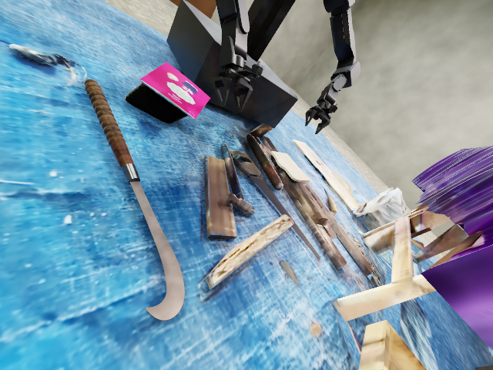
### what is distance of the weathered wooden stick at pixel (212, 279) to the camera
14.6 inches

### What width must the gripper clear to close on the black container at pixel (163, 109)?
2.7 inches

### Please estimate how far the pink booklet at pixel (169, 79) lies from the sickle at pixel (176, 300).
24.8 inches

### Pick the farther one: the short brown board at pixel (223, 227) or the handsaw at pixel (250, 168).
The handsaw

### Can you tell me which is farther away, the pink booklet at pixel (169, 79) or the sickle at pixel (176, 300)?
The pink booklet

